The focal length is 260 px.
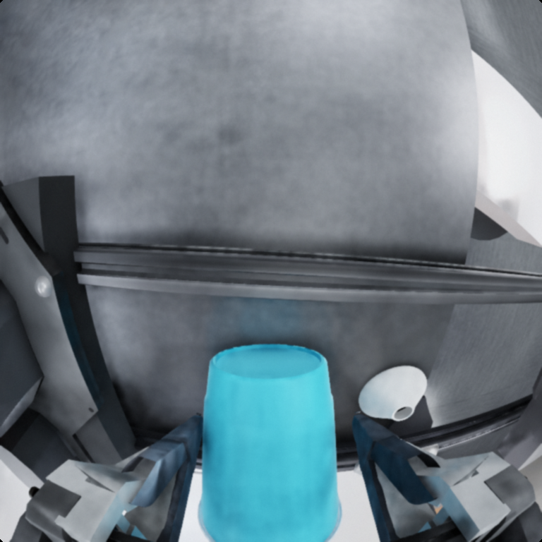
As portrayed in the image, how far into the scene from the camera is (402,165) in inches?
4.78

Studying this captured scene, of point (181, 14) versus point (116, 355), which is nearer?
point (181, 14)

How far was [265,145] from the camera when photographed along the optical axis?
11.9 centimetres

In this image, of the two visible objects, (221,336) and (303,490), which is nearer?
(303,490)

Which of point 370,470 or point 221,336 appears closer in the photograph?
point 370,470

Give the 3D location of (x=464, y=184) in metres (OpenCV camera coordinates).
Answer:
(0.118, -0.052, 0.123)

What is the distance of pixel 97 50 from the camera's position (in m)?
0.094

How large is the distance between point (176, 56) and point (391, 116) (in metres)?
0.120

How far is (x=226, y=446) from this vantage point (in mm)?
95

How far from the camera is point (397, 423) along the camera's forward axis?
0.588ft

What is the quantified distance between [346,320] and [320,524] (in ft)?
0.396

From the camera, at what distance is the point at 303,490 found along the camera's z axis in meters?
0.090

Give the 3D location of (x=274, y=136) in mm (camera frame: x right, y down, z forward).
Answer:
(2, -66, 118)

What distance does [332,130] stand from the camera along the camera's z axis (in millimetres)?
117

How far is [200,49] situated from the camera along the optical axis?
10.1 cm

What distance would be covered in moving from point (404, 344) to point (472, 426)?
0.171 m

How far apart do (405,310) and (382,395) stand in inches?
2.41
